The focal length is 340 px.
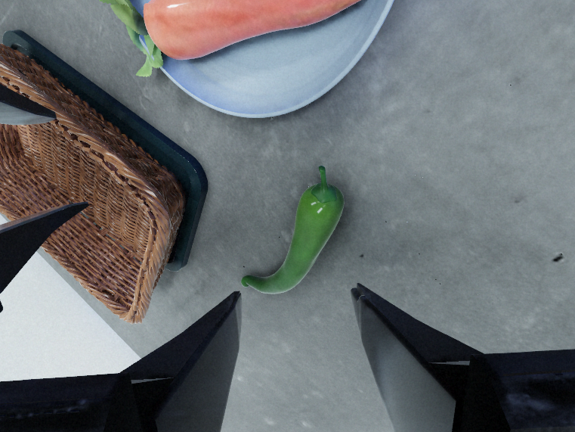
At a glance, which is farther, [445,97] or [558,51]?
[445,97]

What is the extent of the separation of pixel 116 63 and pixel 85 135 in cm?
8.3

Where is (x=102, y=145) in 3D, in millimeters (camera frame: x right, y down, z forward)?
(-136, -52, 252)

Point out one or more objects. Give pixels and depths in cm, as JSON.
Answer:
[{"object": "carrot", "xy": [258, 11], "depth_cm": 17.9}, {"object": "green chili pepper", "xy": [316, 216], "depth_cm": 22.3}]

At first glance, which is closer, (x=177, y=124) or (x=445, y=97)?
(x=445, y=97)

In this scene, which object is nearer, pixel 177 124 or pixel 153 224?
pixel 153 224

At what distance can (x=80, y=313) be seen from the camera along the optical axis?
1.956 ft

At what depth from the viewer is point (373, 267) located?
0.848ft

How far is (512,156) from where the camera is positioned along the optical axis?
0.18m

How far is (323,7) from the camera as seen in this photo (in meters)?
0.17

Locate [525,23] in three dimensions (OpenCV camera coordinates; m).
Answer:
(0.110, -0.089, 0.150)

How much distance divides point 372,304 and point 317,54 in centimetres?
15.3

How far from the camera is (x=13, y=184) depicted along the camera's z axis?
0.40 m

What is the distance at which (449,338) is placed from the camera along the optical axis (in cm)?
8.7

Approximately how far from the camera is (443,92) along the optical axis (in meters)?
0.18

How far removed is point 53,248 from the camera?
37.8cm

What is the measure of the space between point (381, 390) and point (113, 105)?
1.040ft

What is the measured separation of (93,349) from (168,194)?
440 mm
